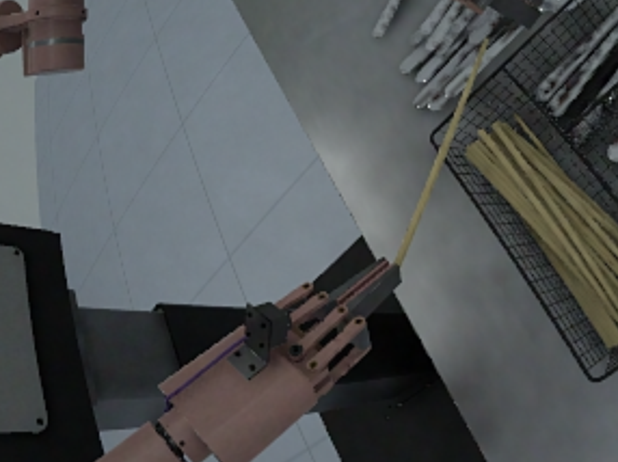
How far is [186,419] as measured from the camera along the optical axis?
0.331 metres

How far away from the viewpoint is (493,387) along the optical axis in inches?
17.41

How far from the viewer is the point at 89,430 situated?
470 millimetres

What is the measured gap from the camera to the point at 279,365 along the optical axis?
0.354m

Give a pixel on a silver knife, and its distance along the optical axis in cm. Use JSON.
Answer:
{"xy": [556, 76], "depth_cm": 42.4}

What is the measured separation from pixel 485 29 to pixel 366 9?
0.187 meters

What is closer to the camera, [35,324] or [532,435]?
[532,435]

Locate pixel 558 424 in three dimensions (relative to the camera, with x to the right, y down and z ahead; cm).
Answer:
(20.9, 16.5, 39.4)

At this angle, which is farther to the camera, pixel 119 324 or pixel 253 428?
pixel 119 324

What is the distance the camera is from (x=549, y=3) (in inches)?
16.70

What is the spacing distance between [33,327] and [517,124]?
0.524 metres

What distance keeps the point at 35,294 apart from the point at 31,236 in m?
0.082

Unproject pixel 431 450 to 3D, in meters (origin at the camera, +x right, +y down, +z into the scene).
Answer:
(0.242, 0.446, 0.993)

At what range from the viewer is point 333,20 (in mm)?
656

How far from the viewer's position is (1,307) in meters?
0.485

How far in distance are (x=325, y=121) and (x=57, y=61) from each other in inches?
12.70

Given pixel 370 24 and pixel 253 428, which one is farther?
pixel 370 24

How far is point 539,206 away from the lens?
40.9cm
